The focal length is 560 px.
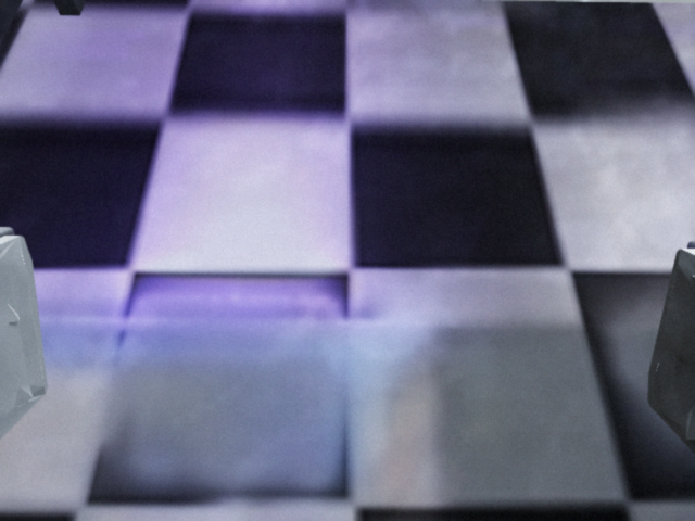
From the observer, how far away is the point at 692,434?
0.071 metres

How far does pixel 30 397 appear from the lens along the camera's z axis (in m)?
0.077

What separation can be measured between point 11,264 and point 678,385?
0.089 m

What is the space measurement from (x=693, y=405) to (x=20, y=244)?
9.0 cm

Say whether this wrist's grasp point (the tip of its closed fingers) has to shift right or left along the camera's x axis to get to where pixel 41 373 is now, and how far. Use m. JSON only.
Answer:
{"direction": "left", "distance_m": 0.044}

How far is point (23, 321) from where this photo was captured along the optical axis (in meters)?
0.076

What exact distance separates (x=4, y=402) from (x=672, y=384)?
0.288ft

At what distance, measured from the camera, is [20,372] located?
75 mm

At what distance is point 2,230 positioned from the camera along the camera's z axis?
0.246 ft

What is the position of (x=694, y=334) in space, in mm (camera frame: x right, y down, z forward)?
(44, 9, 71)

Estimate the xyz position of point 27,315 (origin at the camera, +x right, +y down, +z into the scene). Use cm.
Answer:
(-4.3, 0.7, 7.6)

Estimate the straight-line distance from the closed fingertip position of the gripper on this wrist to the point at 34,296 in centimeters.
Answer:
4.4

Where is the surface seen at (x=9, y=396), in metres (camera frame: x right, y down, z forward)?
(-0.044, 0.018, 0.073)

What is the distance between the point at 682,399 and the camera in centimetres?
7.4

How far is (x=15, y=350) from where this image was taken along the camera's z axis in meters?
0.074

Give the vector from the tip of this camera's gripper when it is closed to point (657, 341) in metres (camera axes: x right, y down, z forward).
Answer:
(0.044, 0.003, 0.001)

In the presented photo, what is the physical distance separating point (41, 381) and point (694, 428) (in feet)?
0.288

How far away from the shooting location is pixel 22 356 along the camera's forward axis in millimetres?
75

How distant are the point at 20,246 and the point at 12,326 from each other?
10 mm

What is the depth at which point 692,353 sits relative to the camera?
0.072 m
